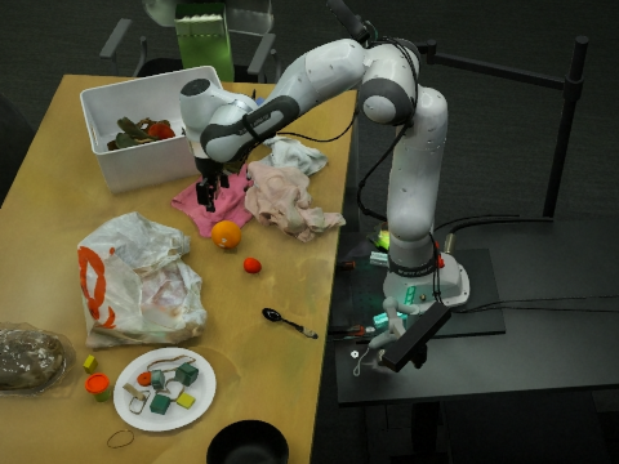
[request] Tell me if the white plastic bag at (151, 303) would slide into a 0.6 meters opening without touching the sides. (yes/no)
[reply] yes
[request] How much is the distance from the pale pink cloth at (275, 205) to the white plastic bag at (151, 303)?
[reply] 0.40 meters
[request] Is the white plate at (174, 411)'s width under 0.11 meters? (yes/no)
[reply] no
